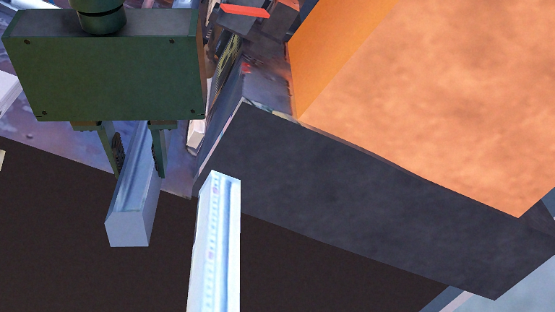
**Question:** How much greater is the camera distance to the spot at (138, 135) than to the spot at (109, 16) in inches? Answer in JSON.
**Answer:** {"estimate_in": 6.2}

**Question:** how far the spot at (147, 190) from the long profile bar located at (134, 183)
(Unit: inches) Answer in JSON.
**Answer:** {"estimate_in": 1.0}

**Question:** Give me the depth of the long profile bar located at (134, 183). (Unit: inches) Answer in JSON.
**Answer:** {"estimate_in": 19.3}

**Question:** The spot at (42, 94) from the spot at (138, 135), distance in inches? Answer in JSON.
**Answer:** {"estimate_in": 5.0}

